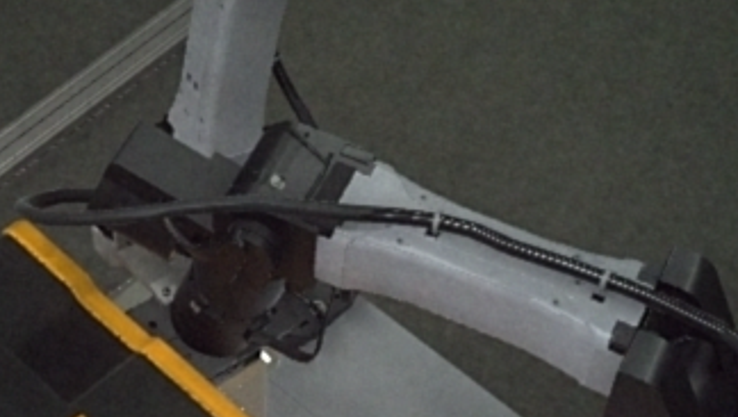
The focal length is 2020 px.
Operator: How far off is the spot at pixel (x=347, y=74) from whoever took this picture, in metres?
Robot: 2.58 m.
Operator: What is the depth value of the spot at pixel (x=445, y=413), in metres?
Robot: 1.52 m.
Operator: Can you tell how far the spot at pixel (x=167, y=235) is from the camera, in metres?
Robot: 1.18 m.
Operator: Would the spot at pixel (x=99, y=244) be farther from the viewpoint than the spot at pixel (x=575, y=297)?
Robot: Yes.
Operator: From this vantage point, how far off is the spot at pixel (x=406, y=263), in metres?
Robot: 1.11 m.
Operator: Find the distance between the spot at pixel (x=89, y=304) and the camera. Answer in metres.
Robot: 1.21 m.
